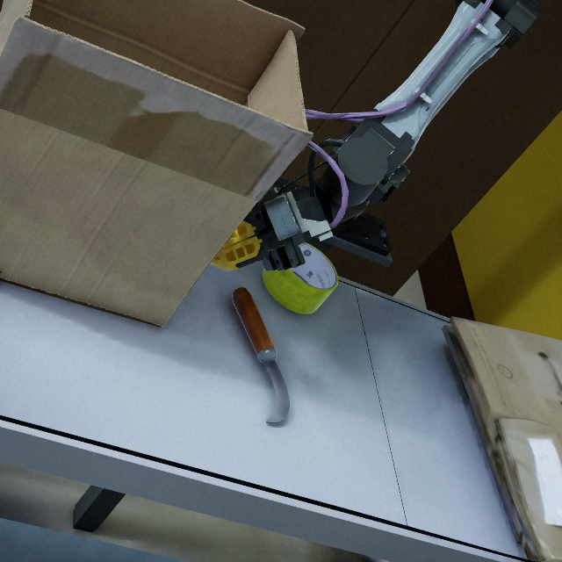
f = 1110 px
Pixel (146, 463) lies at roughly 3.6 ft from the camera.
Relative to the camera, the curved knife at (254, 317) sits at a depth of 4.3 ft.
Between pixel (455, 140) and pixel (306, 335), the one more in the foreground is pixel (306, 335).
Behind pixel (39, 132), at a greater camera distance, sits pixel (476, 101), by 3.7 ft.
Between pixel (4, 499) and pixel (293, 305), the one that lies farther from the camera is pixel (4, 499).
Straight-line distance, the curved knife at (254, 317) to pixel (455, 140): 3.4 ft.
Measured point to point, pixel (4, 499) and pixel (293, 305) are 2.7 ft apart.
